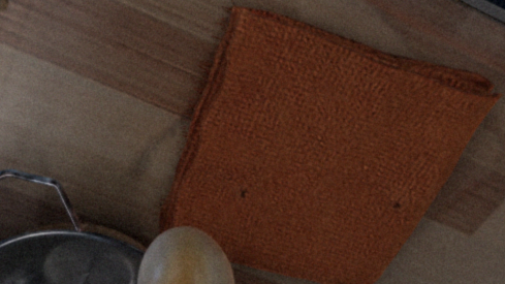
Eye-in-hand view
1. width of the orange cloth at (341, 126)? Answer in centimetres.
Around 10.3 centimeters.
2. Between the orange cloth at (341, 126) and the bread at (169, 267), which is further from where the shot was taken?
The orange cloth.
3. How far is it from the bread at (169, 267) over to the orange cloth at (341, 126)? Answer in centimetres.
Around 8.8 centimeters.
